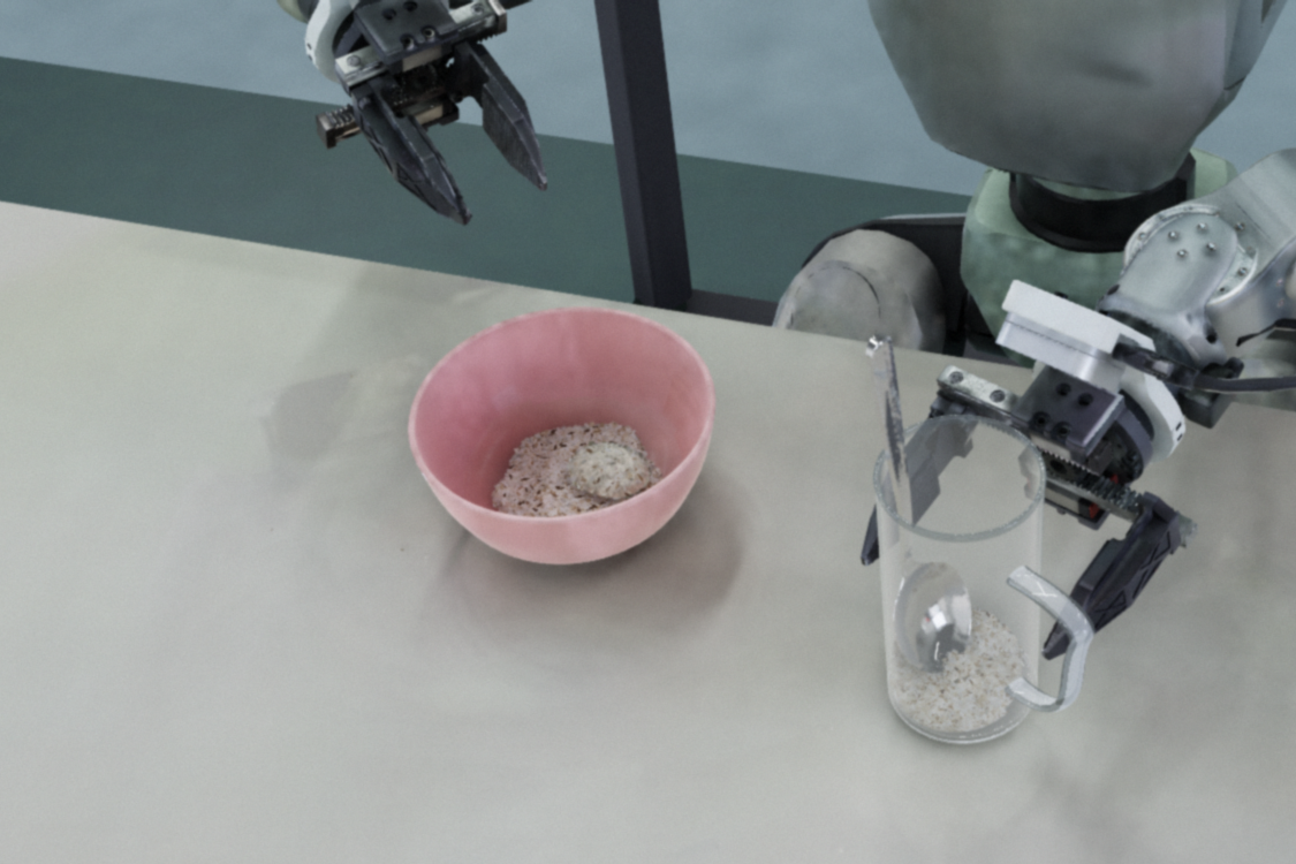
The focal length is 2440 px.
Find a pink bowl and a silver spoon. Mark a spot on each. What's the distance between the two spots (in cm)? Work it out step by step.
Pink bowl: pixel (664, 404), depth ~ 110.4 cm
Silver spoon: pixel (885, 374), depth ~ 89.5 cm
Difference in the image plane ~ 8.5 cm
Depth difference = 110.4 - 89.5 = 20.9 cm
Total distance = sqrt(difference in the image plane**2 + depth difference**2) = sqrt(8.5**2 + 20.9**2) = 22.6 cm
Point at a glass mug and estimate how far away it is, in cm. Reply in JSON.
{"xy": [986, 630], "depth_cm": 93.3}
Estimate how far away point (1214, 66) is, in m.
1.09
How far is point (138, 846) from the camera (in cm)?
98.3
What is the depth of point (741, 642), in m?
1.03
